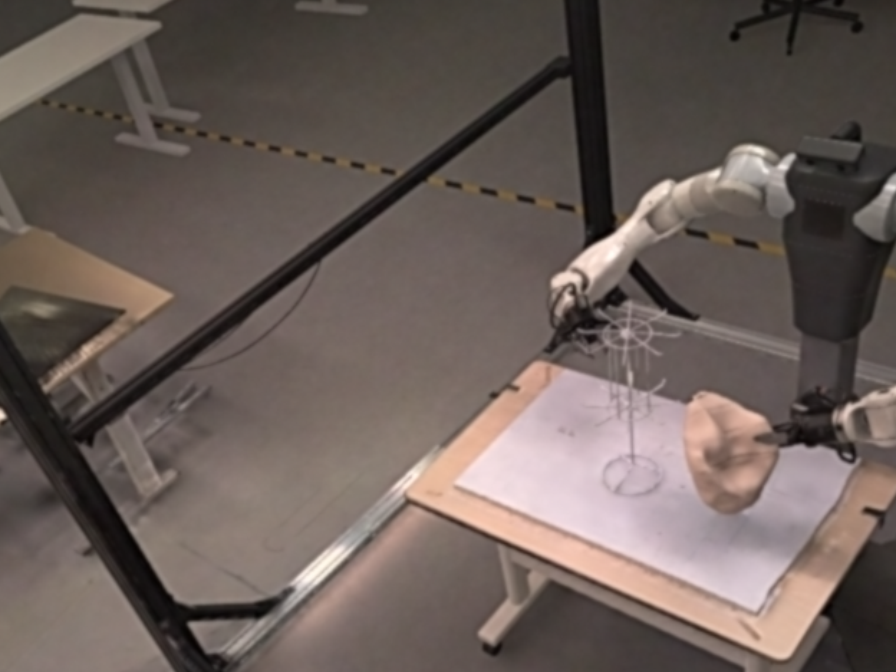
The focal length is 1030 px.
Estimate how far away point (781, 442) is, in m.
2.072
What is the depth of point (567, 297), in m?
2.491
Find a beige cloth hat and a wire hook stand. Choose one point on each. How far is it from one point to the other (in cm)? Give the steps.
Beige cloth hat: at (724, 424), depth ≈ 216.1 cm
Wire hook stand: at (631, 335), depth ≈ 217.9 cm
Difference across the image ≈ 26.9 cm
Depth difference = 217.9 - 216.1 = 1.8 cm
Total distance = sqrt(difference across the image^2 + depth difference^2) = sqrt(26.9^2 + 1.8^2) = 27.0 cm
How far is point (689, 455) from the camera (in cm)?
212.8
